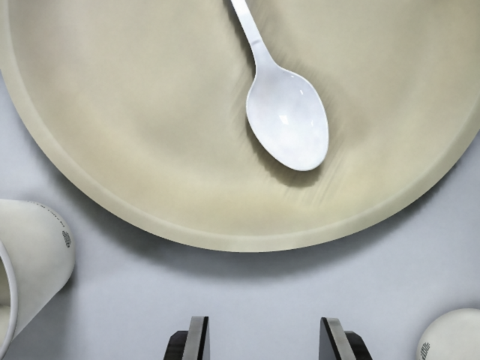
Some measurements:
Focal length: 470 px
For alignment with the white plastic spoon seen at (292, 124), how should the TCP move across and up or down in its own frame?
Right 18mm and up 77mm.
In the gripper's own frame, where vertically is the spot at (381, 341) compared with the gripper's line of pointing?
Down 36mm.
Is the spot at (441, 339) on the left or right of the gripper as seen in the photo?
Right.
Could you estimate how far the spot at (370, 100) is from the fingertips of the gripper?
133mm.
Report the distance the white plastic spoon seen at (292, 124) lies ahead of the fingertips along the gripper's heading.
73mm.
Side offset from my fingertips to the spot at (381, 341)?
Right 66mm.
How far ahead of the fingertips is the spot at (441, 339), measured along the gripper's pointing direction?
41mm.
